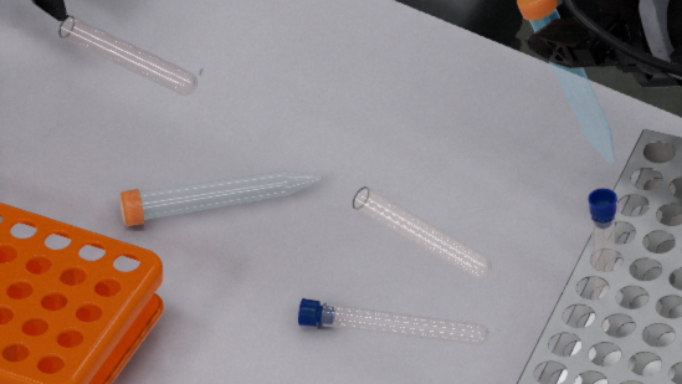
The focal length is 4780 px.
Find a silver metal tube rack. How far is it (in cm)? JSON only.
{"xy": [677, 333], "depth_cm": 265.8}
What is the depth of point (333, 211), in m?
2.836
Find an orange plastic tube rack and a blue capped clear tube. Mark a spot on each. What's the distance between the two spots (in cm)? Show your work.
Orange plastic tube rack: at (73, 346), depth: about 272.8 cm
Blue capped clear tube: at (349, 316), depth: about 275.5 cm
Difference across the image: about 15.7 cm
Depth difference = 275.5 - 272.8 = 2.7 cm
Total distance = sqrt(difference across the image^2 + depth difference^2) = sqrt(15.7^2 + 2.7^2) = 15.9 cm
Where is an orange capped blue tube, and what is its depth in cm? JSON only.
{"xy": [585, 116], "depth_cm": 269.6}
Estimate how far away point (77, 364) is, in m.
2.671
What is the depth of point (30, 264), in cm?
278.0
